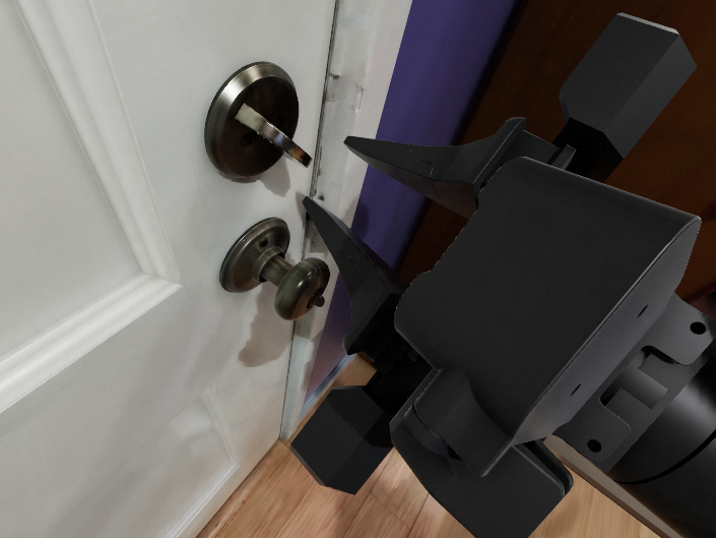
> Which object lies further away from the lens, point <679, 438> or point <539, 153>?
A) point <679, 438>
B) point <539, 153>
B
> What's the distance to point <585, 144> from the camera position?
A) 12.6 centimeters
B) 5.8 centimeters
A
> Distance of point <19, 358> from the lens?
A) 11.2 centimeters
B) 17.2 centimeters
B
